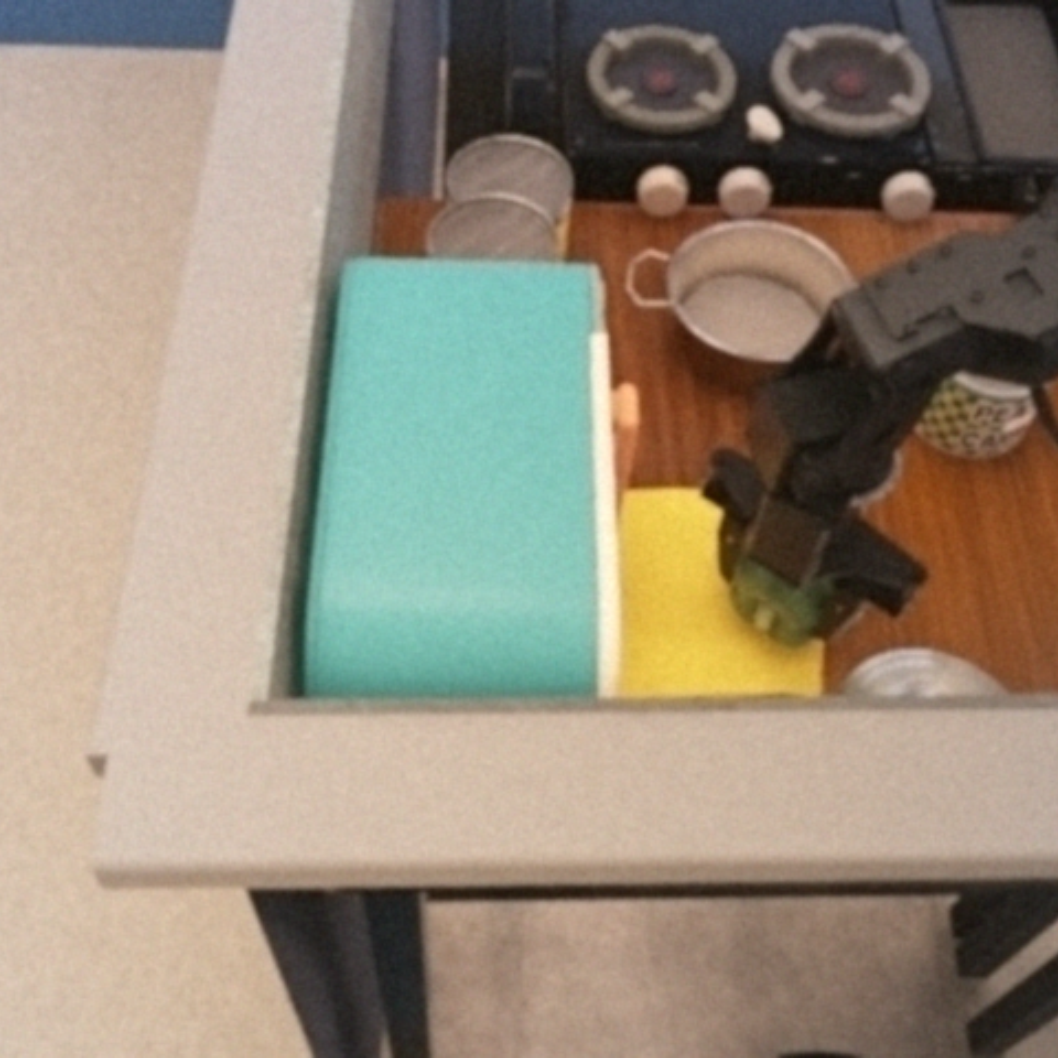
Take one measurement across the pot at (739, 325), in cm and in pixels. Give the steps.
Physical size ~ 9.2 cm
Opposite edges: (676, 343), (793, 227)
Size in pixels = sqrt((793 - 676)**2 + (343 - 227)**2) = 165 px
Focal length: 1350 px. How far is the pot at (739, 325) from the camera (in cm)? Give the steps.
Depth = focal length * physical size / size in pixels = 1350 * 9.2 / 165 = 75.3 cm
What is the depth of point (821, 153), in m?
0.781
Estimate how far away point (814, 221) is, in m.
0.786
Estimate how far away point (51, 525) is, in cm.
148.2
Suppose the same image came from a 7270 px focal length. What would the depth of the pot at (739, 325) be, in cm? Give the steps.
Depth = focal length * physical size / size in pixels = 7270 * 9.2 / 165 = 405.4 cm
